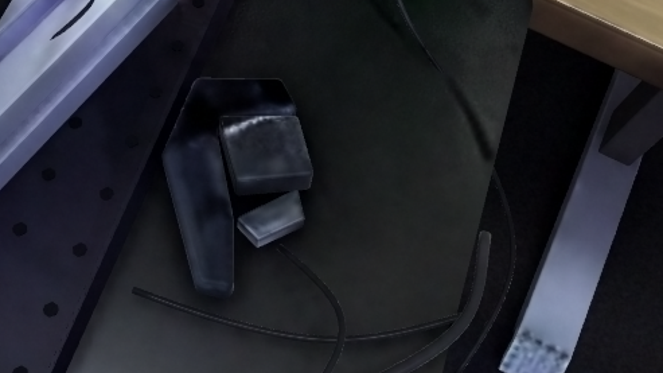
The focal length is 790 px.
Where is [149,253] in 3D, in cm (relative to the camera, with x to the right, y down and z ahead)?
(-7.5, 2.8, 32.5)

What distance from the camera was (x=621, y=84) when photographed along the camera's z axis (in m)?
1.21

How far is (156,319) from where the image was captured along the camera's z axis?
1.034ft

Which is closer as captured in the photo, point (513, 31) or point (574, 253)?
point (513, 31)

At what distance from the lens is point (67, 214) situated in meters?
0.31

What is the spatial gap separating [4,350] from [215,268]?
8.3 cm

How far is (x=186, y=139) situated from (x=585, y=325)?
89.9 cm

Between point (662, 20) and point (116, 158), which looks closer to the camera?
point (116, 158)

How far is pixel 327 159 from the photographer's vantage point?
35.1cm

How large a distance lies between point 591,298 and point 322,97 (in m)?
0.81

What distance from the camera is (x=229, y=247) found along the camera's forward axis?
1.030 ft

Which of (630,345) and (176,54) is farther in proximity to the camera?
(630,345)

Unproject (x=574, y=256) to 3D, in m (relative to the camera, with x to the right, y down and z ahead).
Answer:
(0.332, 0.095, 1.093)

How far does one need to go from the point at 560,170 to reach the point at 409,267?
90.9 centimetres

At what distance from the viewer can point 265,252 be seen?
1.087 feet

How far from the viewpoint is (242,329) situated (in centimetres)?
31.3

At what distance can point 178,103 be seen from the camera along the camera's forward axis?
343mm

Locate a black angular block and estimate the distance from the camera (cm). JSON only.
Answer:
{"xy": [202, 216], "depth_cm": 31.7}
